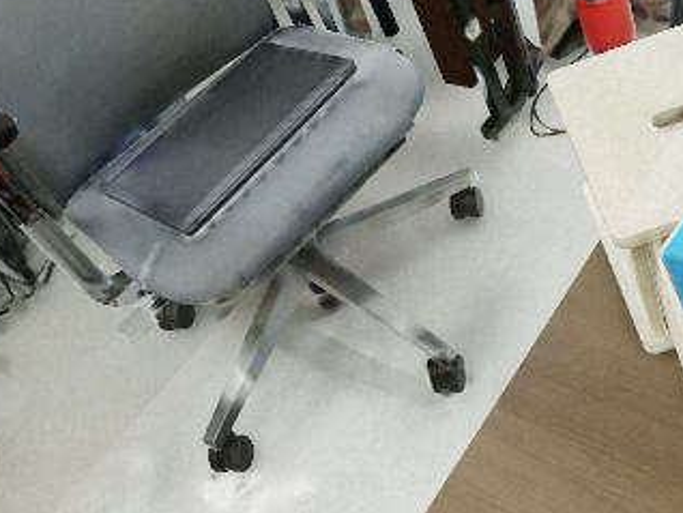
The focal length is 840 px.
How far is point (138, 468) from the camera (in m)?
1.491
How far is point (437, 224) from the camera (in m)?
1.666
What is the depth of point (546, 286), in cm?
147.3
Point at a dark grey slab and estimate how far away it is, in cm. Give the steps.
Position in the image: (282, 84)
Edge pixels: (143, 216), (309, 51)
Apparent size = sqrt((309 - 143)^2 + (216 - 51)^2) = 234 px
Actual size: about 35.6 cm
Depth = focal length * actual size / apparent size = 840 * 35.6 / 234 = 127.8 cm
